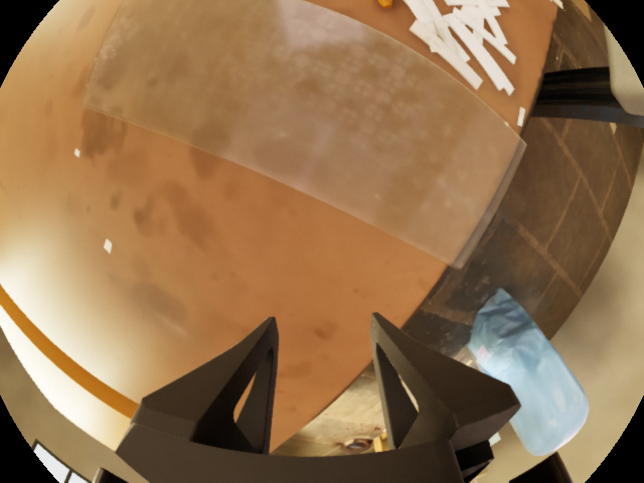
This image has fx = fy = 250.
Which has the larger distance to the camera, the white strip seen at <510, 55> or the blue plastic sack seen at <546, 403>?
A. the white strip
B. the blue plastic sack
B. the blue plastic sack
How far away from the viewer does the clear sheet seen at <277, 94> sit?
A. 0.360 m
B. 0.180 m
B. 0.180 m
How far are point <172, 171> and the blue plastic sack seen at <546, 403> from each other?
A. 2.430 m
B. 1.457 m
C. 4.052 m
B. 1.457 m
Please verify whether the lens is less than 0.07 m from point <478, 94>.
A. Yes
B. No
B. No
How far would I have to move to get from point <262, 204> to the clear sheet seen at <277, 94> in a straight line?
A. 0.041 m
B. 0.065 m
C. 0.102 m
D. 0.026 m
C. 0.102 m
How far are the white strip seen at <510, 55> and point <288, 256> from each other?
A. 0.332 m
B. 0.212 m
A. 0.332 m
